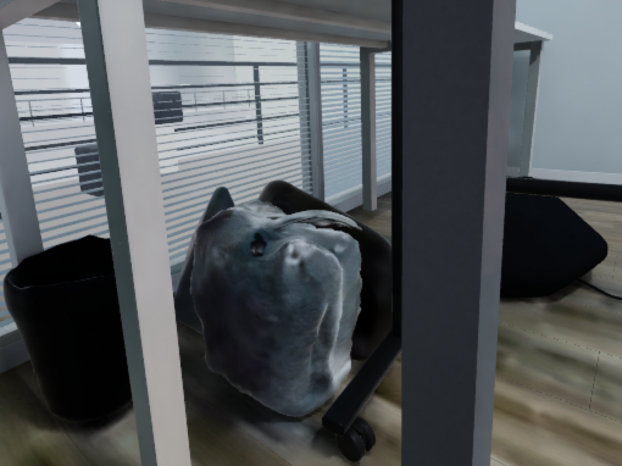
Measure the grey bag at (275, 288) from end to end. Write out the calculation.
Real size ≈ 31.7 cm
Opposite edges: (259, 402), (286, 214)
Size in pixels = √((286 − 259)² + (402 − 214)²) = 190 px
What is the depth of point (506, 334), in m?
0.91
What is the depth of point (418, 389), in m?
0.32
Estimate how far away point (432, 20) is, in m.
0.26
